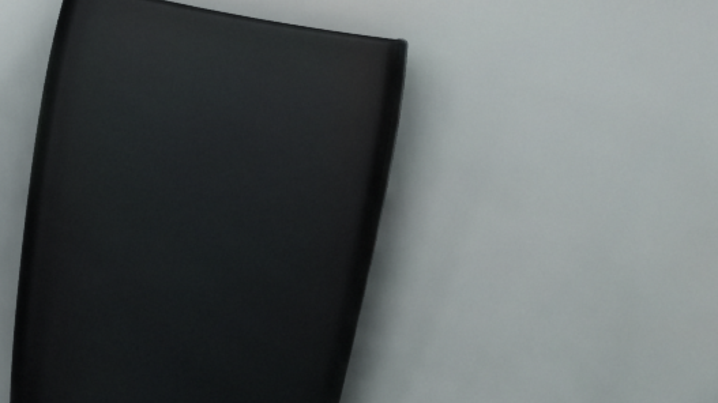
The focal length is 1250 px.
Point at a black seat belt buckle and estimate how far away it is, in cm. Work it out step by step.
Location: (213, 399)
Edge pixels: (20, 259), (358, 322)
Size in the image = sqrt((358 - 20)^2 + (322 - 259)^2) = 344 px
Actual size ≈ 4.8 cm
Distance from the camera = focal length * actual size / size in the image = 1250 * 4.8 / 344 = 17.4 cm
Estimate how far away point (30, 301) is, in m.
0.175
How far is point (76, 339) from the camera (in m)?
0.176
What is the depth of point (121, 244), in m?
0.174
